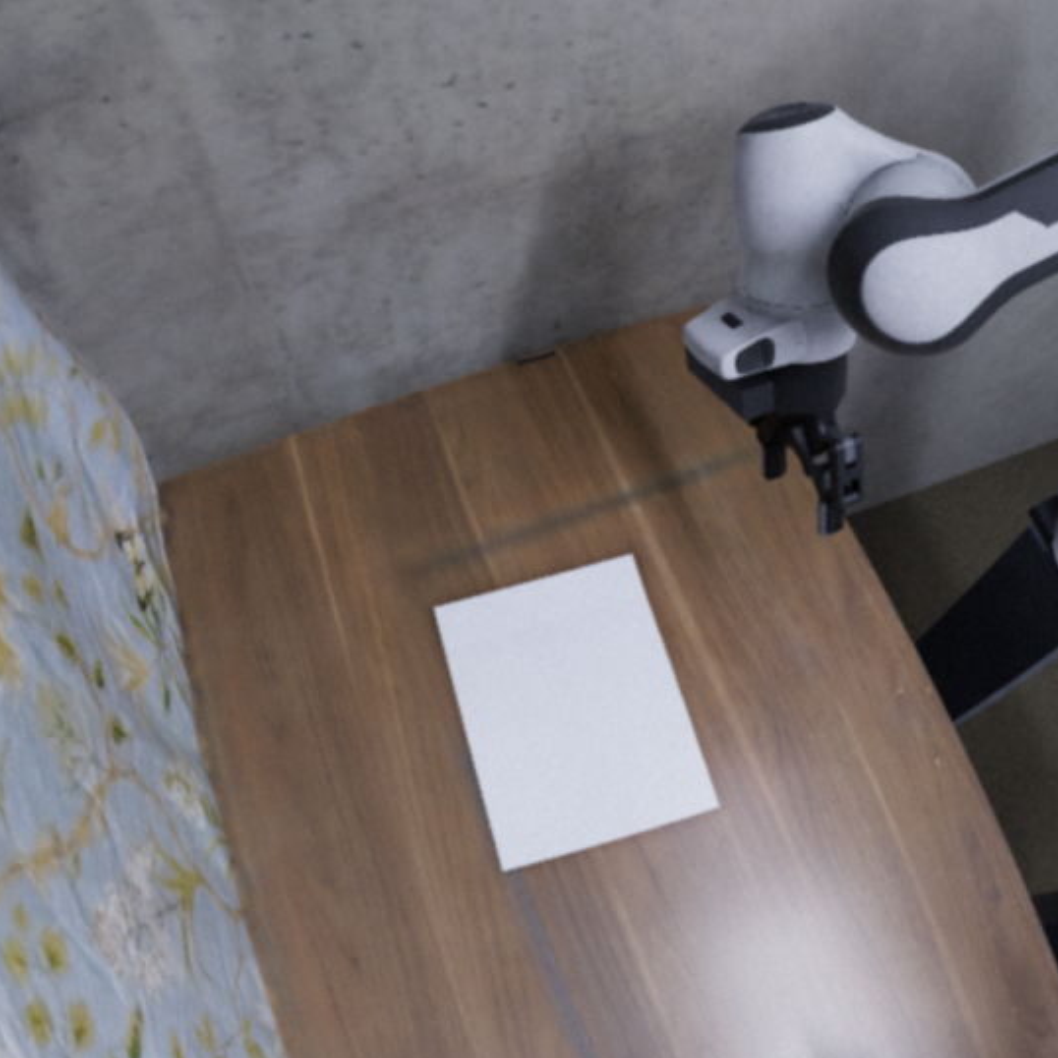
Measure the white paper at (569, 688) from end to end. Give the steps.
Physical size: about 27.7 cm
Edges: (540, 580), (611, 840)
Size in the image = sqrt((611 - 540)^2 + (840 - 580)^2) = 270 px
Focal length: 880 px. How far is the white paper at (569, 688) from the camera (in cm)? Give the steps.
Distance = focal length * physical size / size in the image = 880 * 27.7 / 270 = 90.3 cm
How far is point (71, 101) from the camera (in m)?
0.592
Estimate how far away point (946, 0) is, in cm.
72.5
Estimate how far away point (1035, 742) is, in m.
1.604
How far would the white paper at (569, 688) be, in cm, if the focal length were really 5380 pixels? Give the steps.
Distance = focal length * physical size / size in the image = 5380 * 27.7 / 270 = 551.9 cm
